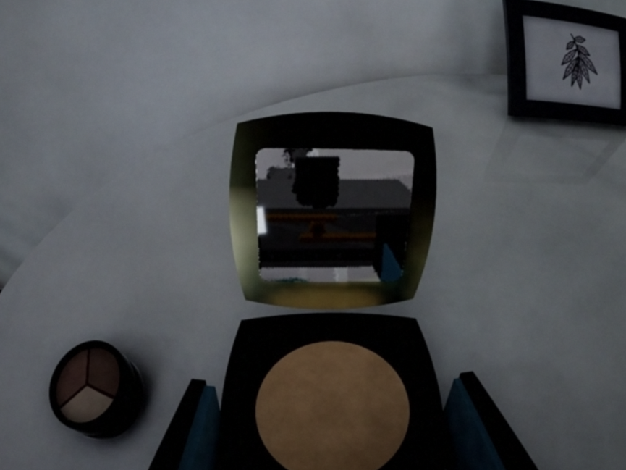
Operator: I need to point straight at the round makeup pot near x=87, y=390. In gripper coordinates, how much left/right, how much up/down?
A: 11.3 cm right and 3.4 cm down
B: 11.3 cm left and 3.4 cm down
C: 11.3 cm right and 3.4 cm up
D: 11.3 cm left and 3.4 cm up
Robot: B
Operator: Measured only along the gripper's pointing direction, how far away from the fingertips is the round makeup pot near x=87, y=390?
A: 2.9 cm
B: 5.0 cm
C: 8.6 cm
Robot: A
